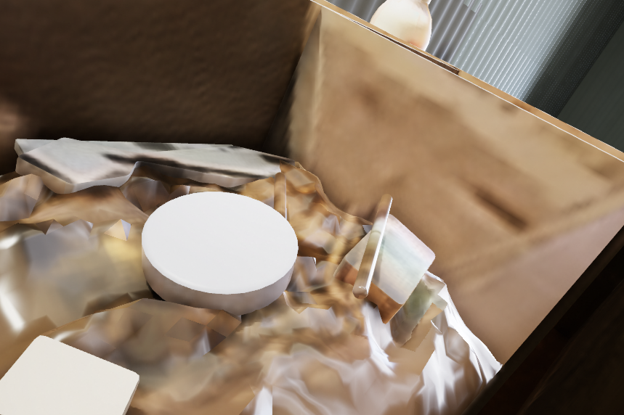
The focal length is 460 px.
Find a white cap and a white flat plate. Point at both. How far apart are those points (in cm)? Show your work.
White cap: pixel (227, 275), depth ~ 7.9 cm
White flat plate: pixel (68, 164), depth ~ 9.3 cm
Difference in the image plane ~ 4.1 cm
Depth difference = 9.3 - 7.9 = 1.4 cm
Straight-line distance = sqrt(difference in the image plane**2 + depth difference**2) = sqrt(4.1**2 + 1.4**2) = 4.3 cm
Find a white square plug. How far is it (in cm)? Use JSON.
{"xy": [62, 395], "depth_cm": 5.4}
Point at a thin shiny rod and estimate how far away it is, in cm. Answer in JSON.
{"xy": [362, 281], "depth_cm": 8.5}
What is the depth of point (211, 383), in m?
0.072
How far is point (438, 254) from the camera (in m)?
0.126
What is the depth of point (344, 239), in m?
0.121
